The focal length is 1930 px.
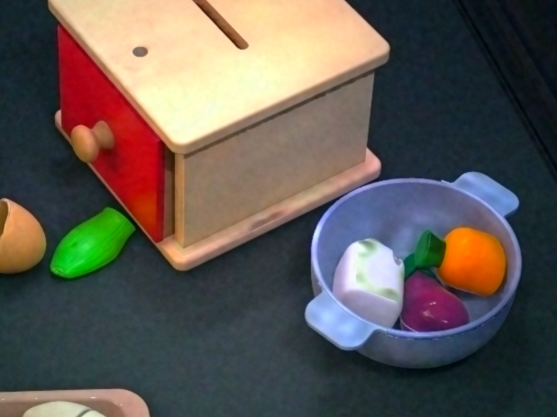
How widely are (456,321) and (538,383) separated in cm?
6.5

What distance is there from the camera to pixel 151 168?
1109mm

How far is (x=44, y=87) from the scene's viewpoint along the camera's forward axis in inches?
49.29

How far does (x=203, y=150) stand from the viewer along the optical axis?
1096 mm

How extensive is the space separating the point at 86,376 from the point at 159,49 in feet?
0.63

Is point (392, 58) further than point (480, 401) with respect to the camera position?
Yes

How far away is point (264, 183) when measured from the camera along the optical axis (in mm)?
1153

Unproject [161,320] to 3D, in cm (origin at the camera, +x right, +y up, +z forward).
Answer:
(-6.8, -6.5, 112.8)

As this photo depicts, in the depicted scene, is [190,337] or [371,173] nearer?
[190,337]

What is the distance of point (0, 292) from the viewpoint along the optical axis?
1.14m

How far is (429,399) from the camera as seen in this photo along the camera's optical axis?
1.10 meters

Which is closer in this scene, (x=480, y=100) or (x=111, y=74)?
(x=111, y=74)

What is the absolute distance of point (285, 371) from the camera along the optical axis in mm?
1106

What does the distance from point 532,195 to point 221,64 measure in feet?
0.74

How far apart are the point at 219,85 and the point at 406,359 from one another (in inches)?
7.42

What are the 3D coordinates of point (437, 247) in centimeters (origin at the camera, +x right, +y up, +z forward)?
(9.2, -2.2, 111.6)

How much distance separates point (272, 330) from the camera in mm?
1126
